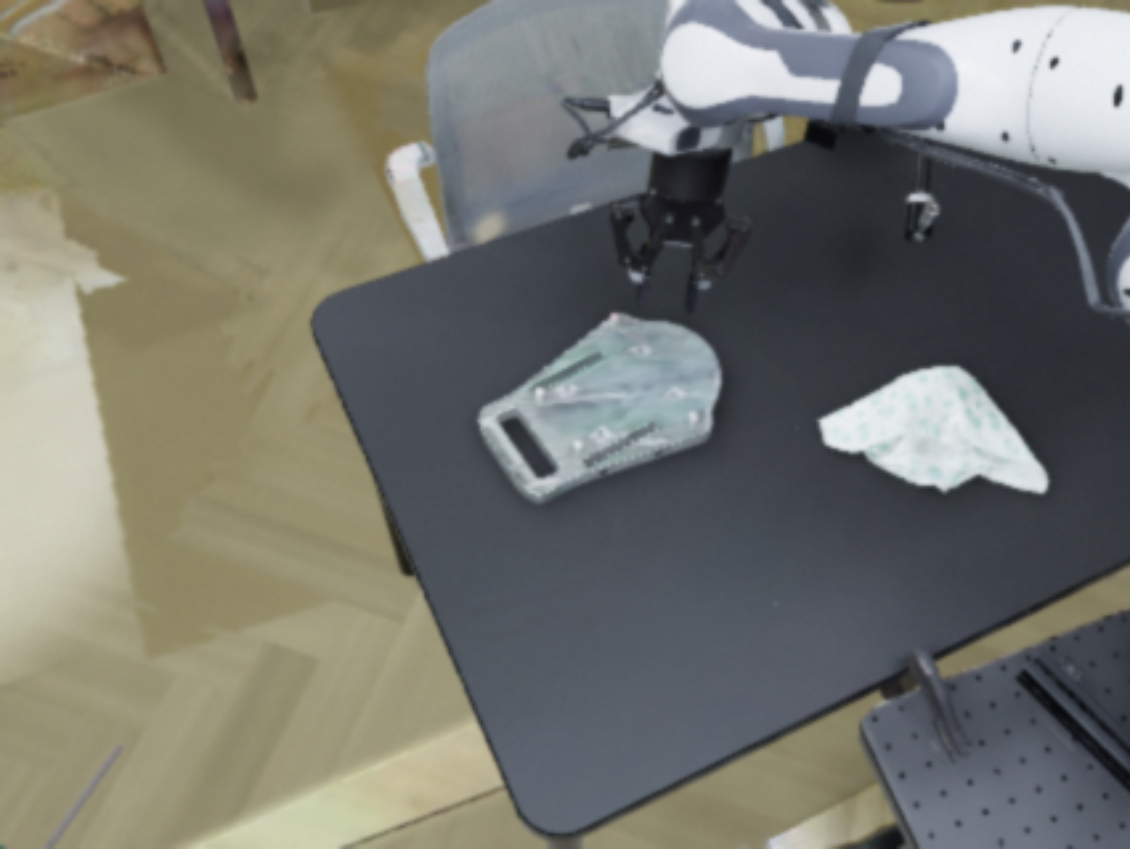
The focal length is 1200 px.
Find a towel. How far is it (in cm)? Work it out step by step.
Position in the image: (937, 444)
Edges: (820, 424), (1015, 430)
Size in pixels = √((1015 - 820)² + (430 - 424)²) = 195 px
Physical size ≈ 22.3 cm
Distance = focal length × physical size / size in pixels = 1200 × 22.3 / 195 = 137.2 cm
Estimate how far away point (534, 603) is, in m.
1.240
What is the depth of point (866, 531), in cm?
131.6
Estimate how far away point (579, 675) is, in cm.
120.4
